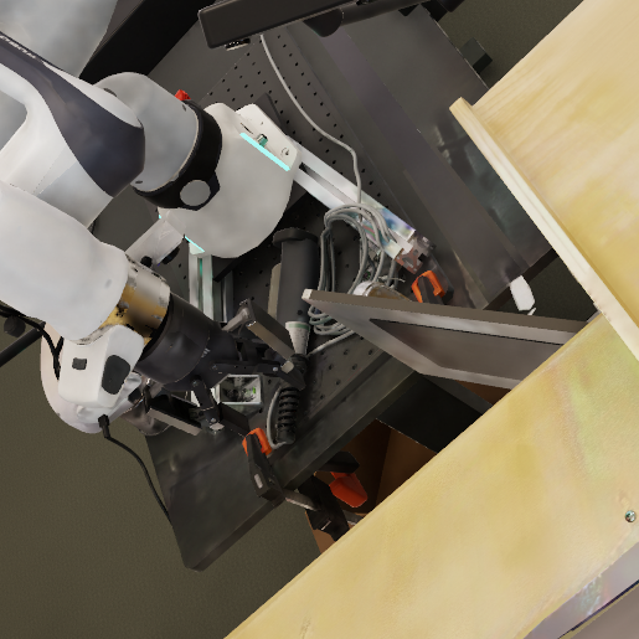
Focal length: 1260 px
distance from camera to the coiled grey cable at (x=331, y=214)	1.41 m
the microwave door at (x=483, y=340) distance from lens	0.97 m
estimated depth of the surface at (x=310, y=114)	1.59 m
